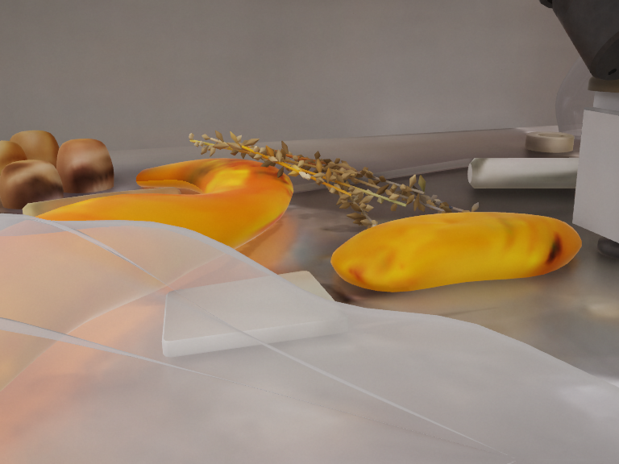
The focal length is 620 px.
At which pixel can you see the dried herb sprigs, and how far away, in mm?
(265,152), 489 mm

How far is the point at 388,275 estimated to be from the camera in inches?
13.04

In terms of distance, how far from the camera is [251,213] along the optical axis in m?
0.374

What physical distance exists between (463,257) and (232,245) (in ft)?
0.428

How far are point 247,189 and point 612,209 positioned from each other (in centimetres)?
22.5

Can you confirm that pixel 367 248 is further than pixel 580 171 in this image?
No

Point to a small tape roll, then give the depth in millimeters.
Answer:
(551, 138), 689 millimeters

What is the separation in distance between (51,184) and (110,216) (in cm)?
22.2

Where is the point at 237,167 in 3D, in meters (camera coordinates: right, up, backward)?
(-0.055, 0.049, -0.469)

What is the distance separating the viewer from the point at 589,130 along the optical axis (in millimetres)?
376

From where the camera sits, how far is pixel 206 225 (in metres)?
0.342

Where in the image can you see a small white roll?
(494, 169)

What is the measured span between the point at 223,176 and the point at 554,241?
0.766 feet

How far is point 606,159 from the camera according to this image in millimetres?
364

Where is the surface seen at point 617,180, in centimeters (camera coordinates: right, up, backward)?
(17.8, 3.0, -35.7)

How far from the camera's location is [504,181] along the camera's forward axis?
530 mm

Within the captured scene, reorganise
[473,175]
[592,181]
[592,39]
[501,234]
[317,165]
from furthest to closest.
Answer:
[473,175]
[317,165]
[592,181]
[501,234]
[592,39]

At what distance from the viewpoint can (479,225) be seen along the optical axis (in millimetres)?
354

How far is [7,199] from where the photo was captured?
19.50 inches

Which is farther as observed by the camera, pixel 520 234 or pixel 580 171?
pixel 580 171
